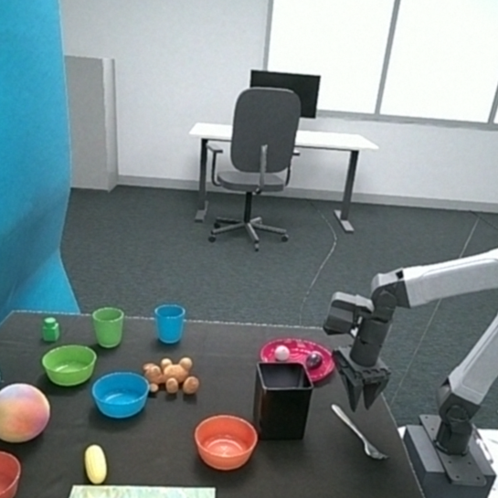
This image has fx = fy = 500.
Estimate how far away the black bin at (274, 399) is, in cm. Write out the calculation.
True size ~ 15.9 cm
Opposite edges: (283, 362), (283, 440)
Size in pixels = 440 - 362 = 78 px
Distance = focal length * true size / size in pixels = 500 * 15.9 / 78 = 101.9 cm
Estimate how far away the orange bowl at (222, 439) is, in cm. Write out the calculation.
True size ~ 11.3 cm
Opposite edges: (196, 442), (255, 442)
Size in pixels = 255 - 196 = 59 px
Distance = focal length * true size / size in pixels = 500 * 11.3 / 59 = 95.8 cm
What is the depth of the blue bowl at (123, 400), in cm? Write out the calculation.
True size ~ 11.5 cm
Opposite edges: (93, 395), (146, 395)
Size in pixels = 146 - 93 = 53 px
Distance = focal length * true size / size in pixels = 500 * 11.5 / 53 = 108.5 cm
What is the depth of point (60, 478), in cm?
89.2
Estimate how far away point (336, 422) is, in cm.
109.1
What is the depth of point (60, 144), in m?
1.63
